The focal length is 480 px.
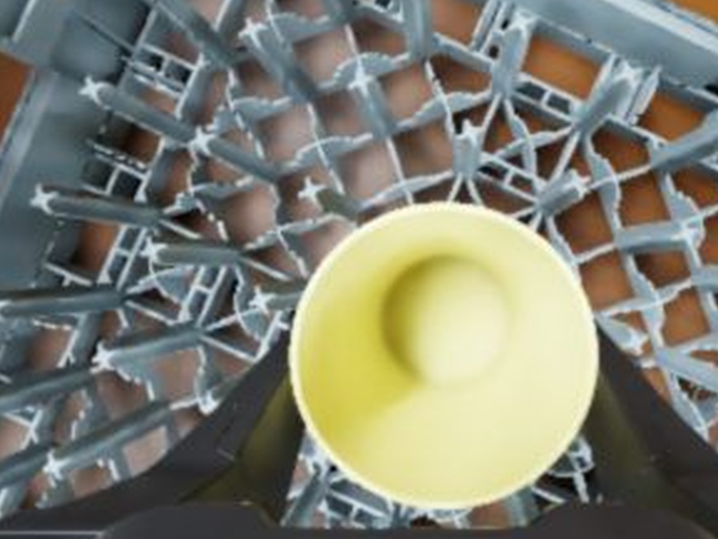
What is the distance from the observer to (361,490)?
0.308 metres

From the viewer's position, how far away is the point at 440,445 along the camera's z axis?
146 mm

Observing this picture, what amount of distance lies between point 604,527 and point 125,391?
0.356m

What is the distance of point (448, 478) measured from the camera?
0.420 ft

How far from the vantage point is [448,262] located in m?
0.195

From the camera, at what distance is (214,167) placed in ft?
1.080

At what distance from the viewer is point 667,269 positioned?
27.4 cm

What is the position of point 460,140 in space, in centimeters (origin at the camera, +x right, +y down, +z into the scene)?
(4.7, -5.7, 20.9)

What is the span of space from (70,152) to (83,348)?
0.117 m

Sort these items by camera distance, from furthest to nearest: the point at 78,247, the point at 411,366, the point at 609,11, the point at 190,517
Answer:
1. the point at 78,247
2. the point at 609,11
3. the point at 411,366
4. the point at 190,517

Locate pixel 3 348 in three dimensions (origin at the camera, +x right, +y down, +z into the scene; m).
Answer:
(-0.202, 0.047, 0.334)

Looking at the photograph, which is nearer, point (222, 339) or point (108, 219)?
point (108, 219)

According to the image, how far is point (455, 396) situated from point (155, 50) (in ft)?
0.885

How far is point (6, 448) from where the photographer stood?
35.7 centimetres

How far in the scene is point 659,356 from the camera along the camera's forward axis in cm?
25.9

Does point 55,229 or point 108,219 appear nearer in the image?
point 108,219

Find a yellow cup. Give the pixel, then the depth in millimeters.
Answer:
(383, 373), 181 millimeters
